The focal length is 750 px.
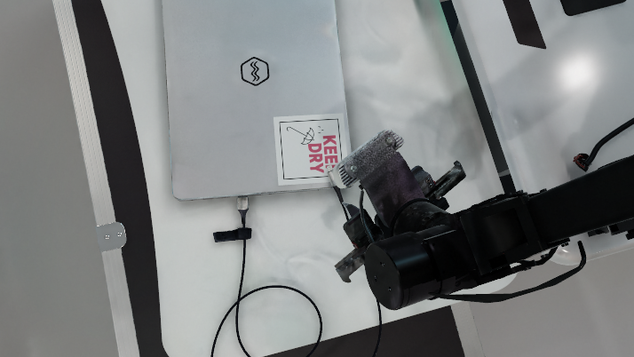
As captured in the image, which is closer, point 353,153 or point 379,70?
point 353,153

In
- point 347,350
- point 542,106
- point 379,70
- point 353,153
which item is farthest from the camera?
point 347,350

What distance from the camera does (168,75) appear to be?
3.164 ft

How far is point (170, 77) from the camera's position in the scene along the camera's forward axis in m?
0.964

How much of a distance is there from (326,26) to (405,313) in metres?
0.385

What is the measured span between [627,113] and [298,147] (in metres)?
0.409

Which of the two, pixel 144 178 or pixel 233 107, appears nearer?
pixel 233 107

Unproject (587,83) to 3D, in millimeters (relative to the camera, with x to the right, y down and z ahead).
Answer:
(337, -119, 939)

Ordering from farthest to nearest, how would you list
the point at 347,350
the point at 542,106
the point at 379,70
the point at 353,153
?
the point at 347,350, the point at 379,70, the point at 542,106, the point at 353,153

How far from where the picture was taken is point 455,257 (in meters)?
0.647

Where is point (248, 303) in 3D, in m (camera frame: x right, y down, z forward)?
(-0.085, 0.154, 0.929)

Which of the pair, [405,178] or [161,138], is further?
[161,138]

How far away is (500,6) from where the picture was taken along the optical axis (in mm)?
959

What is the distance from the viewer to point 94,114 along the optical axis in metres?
1.157

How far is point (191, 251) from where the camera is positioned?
93.8cm

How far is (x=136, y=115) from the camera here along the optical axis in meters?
0.973

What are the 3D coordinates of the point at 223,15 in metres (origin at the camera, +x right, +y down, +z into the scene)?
(-0.123, -0.213, 0.988)

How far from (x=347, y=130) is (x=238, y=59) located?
0.556 feet

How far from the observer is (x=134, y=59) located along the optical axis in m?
0.990

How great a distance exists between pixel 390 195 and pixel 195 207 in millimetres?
312

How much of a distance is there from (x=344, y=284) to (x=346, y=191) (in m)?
0.119

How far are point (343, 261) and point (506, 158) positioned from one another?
11.71 inches

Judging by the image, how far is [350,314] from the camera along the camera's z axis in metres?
0.934
